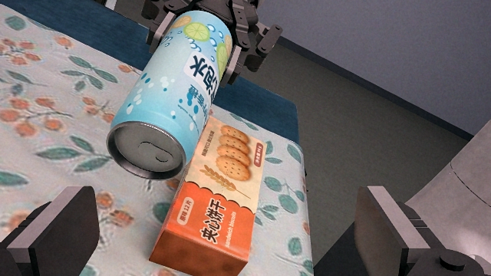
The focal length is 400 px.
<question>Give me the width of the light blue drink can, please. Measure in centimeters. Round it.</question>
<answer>5 cm</answer>
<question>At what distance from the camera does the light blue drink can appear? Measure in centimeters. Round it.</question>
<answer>24 cm</answer>
